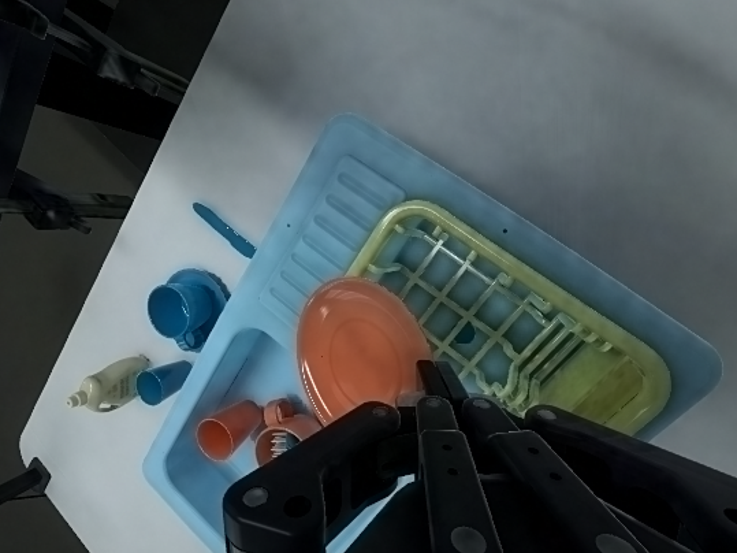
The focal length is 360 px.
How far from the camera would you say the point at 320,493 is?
0.079 meters

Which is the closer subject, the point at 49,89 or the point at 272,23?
the point at 272,23

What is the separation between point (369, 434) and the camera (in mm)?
104

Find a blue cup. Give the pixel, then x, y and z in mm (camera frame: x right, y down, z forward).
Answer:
(148,388), at (-257, 131, 399)

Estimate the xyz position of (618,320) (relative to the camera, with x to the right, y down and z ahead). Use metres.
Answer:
(0.134, 0.025, 0.206)

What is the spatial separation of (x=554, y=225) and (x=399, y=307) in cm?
19.1

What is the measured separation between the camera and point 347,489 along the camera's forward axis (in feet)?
0.322

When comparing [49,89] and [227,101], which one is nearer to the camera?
[227,101]

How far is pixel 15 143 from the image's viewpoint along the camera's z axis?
34.1 cm

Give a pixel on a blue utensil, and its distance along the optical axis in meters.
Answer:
(246, 248), 0.384 meters

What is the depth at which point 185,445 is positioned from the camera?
0.347 m

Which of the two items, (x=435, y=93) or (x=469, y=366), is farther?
(x=435, y=93)

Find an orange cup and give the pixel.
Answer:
(233, 430)

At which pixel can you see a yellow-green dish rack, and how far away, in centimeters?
[602, 366], 21.2 centimeters

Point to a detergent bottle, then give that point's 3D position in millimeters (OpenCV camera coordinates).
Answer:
(115,378), at (-300, 122, 403)

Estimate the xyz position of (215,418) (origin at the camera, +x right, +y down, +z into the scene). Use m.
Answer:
(-0.139, 0.128, 0.311)

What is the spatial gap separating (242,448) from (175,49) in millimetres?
999

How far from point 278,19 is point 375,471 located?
1.293 ft

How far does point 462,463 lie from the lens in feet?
0.275

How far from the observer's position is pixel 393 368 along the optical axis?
18.3 cm

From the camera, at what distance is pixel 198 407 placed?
12.42 inches

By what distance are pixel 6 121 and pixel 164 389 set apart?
296 mm
